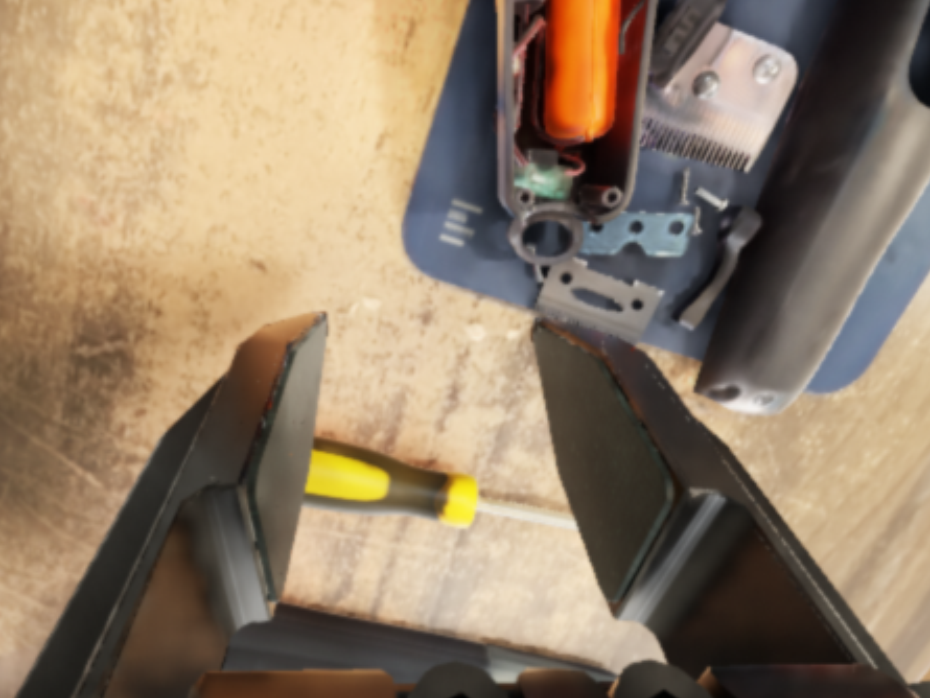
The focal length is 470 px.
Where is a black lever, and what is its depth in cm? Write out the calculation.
Location: (730, 239)
Endpoints: (686, 327), (748, 207)
Apparent span = √((748 − 686)² + (327 − 207)²) = 135 px
Actual span ≈ 4.3 cm
Distance from the camera = focal length × actual span ÷ apparent span = 470 × 4.3 ÷ 135 = 15.0 cm
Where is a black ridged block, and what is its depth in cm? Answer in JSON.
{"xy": [669, 53], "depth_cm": 13.7}
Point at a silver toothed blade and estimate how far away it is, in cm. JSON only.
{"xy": [676, 111], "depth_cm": 14.8}
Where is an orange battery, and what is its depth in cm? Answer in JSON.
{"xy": [571, 34], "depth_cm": 12.3}
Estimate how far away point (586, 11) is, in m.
0.121
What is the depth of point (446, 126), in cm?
15.2
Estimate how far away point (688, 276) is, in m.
0.166
